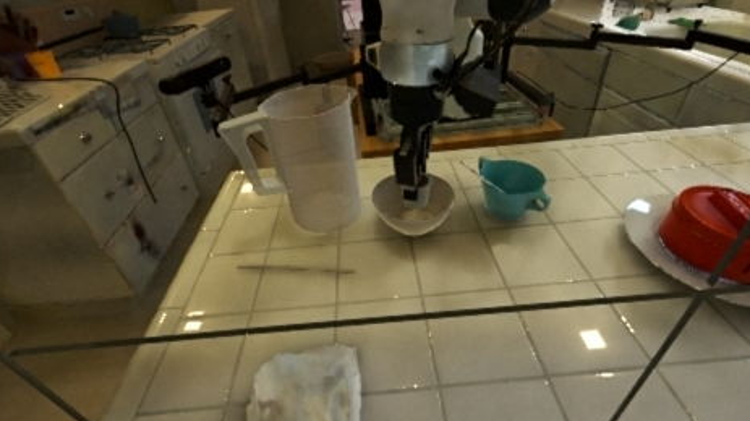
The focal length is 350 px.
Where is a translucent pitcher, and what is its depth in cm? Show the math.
Pixel: (295, 151)
Edge pixels: (239, 162), (356, 157)
Span in pixels = sqrt((356 - 239)**2 + (162 - 157)**2) = 117 px
Physical span ~ 16.5 cm
Depth = focal length * physical span / span in pixels = 350 * 16.5 / 117 = 49.4 cm
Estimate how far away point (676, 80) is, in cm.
117.8
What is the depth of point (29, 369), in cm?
141.5
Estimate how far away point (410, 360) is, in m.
0.388
